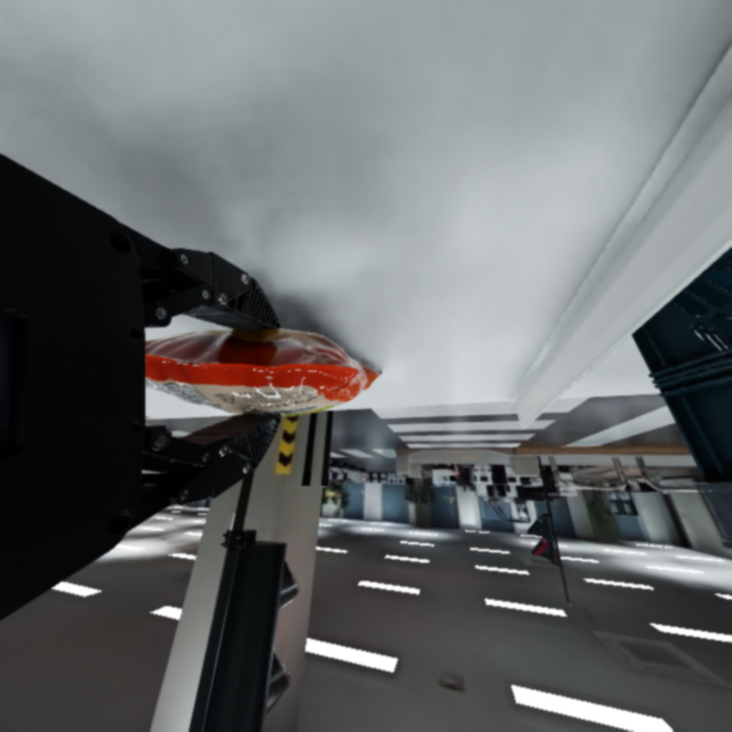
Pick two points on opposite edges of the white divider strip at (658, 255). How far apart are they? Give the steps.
Actual size: about 4.7 cm
Opposite edges: (615, 229), (694, 278)
Size in the image = sqrt((694 - 615)^2 + (278 - 229)^2) = 93 px
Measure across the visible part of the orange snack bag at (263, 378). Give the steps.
Actual size: about 5.6 cm
Opposite edges: (263, 329), (263, 413)
Size in the image = 413 - 329 = 84 px
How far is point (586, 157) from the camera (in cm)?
11.1
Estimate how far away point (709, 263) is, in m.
0.10
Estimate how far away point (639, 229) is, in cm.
13.5
